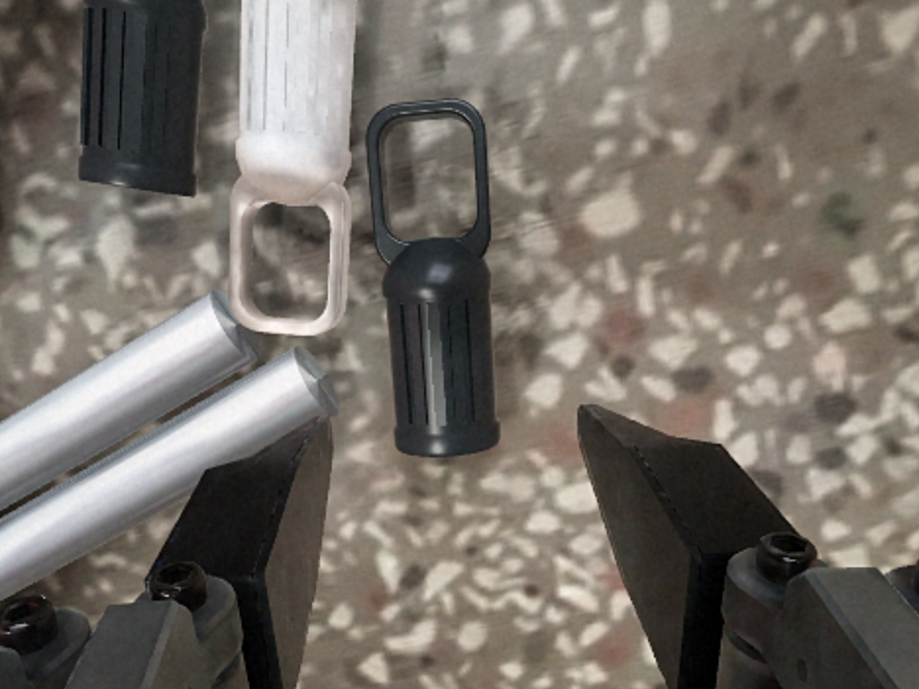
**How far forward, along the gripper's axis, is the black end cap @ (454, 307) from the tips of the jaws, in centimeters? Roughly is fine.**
5 cm

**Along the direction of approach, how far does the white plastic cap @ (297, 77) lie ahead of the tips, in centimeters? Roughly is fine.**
6 cm

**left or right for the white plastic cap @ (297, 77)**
Left

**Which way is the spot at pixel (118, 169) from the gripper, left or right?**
Left

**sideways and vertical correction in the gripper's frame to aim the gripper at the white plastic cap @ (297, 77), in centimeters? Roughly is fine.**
3 cm left and 6 cm up

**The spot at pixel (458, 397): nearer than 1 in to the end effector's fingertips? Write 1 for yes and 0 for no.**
0

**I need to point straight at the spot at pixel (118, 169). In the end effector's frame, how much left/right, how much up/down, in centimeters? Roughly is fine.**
7 cm left and 4 cm up

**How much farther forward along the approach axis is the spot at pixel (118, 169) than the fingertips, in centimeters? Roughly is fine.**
6 cm

